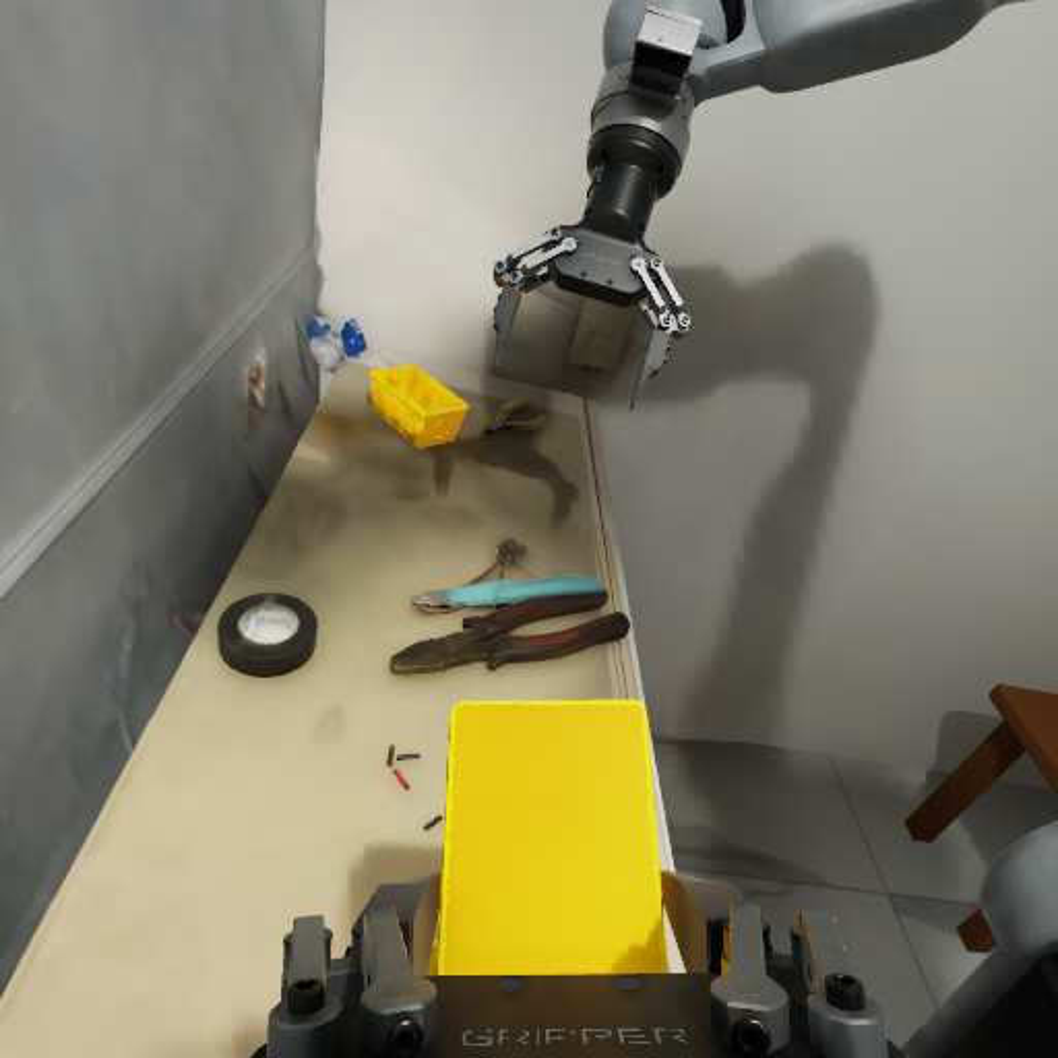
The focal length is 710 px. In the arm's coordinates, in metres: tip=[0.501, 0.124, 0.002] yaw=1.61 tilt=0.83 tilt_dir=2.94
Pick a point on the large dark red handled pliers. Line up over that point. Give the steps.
Large dark red handled pliers: pixel (490, 639)
Spot straight below the gripper: (482, 1008)
Gap right in the picture: about 0.012 m
Gap up in the picture: about 0.293 m
Picture right, in the arm's axes = (cos(yaw), sin(yaw)) = (cos(1.61), sin(1.61)) = (-0.039, 0.999)
Picture up, in the arm's axes = (-sin(yaw), cos(yaw)) = (-0.999, -0.039)
Move = gap right * picture right + gap up * picture up = 0.012 * (-0.039, 0.999) + 0.293 * (-0.999, -0.039) = (-0.293, 0.001) m
New position = tip + move = (0.501, 0.124) + (-0.293, 0.001) = (0.208, 0.125) m
Distance to move = sqrt((-0.293)^2 + 0.001^2) = 0.293 m
Already lined up (within 0.02 m)? 0.293 >= 0.02, so no
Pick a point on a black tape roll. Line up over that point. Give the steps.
Black tape roll: pixel (261, 637)
Spot straight below the gripper: (482, 1008)
Gap right in the picture: about -0.155 m
Gap up in the picture: about 0.259 m
Picture right, in the arm's axes = (cos(yaw), sin(yaw)) = (cos(1.61), sin(1.61)) = (-0.039, 0.999)
Picture up, in the arm's axes = (-sin(yaw), cos(yaw)) = (-0.999, -0.039)
Move = gap right * picture right + gap up * picture up = -0.155 * (-0.039, 0.999) + 0.259 * (-0.999, -0.039) = (-0.253, -0.165) m
New position = tip + move = (0.501, 0.124) + (-0.253, -0.165) = (0.248, -0.041) m
Distance to move = sqrt((-0.253)^2 + (-0.165)^2) = 0.302 m
Already lined up (within 0.02 m)? 0.302 >= 0.02, so no
